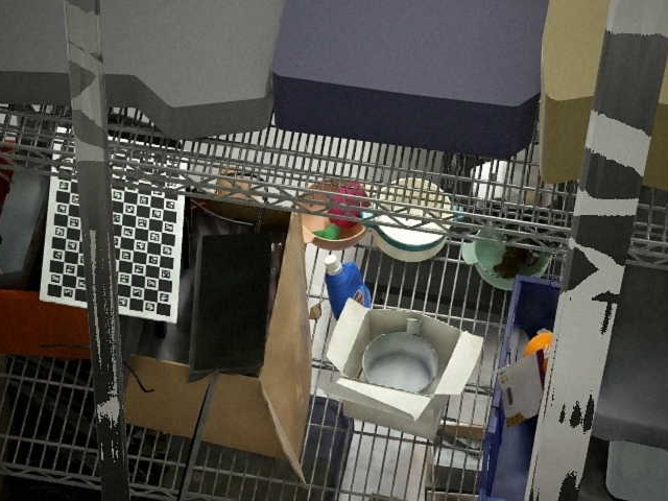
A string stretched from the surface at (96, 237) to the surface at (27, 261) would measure 5 ft.
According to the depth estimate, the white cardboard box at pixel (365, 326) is 14 ft from the camera.
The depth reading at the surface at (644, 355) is 13 ft.
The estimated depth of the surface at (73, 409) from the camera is 16 ft.
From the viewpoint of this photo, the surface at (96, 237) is 9 ft away.
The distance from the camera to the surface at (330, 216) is 12 ft.
